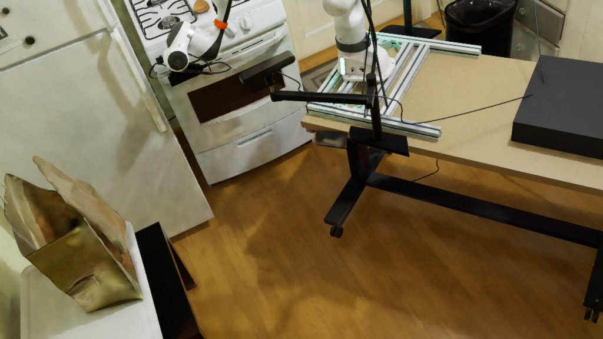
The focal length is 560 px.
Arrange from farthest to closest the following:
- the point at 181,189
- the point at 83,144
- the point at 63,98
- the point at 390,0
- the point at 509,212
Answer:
the point at 390,0 → the point at 181,189 → the point at 509,212 → the point at 83,144 → the point at 63,98

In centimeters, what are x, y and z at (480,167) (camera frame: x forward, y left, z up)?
(180.9, -57.9, 0.7)

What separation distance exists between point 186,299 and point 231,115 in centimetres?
95.9

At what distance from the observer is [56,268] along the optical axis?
5.436ft

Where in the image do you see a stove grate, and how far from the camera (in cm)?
(133, 8), 248.6 cm

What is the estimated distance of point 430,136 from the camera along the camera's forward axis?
1.888 metres

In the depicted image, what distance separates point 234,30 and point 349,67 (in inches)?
21.71

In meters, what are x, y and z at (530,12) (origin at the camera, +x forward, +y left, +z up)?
(2.765, -1.134, 0.781)

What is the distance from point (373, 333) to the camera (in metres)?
2.256

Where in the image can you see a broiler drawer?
(290,126)

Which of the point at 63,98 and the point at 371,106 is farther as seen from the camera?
the point at 63,98

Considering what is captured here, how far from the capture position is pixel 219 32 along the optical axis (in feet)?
6.536

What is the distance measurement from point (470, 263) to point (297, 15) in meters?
1.791

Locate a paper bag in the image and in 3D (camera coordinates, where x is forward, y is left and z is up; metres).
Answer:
(95,235), at (1.639, 0.605, -0.195)

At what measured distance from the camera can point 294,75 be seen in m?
2.640

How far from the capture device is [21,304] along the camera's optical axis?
1.944m

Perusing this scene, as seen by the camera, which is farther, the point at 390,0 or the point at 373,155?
the point at 390,0

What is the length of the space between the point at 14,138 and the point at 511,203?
2092 millimetres

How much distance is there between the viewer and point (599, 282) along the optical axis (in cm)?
207.1

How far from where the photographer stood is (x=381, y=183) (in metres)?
2.594
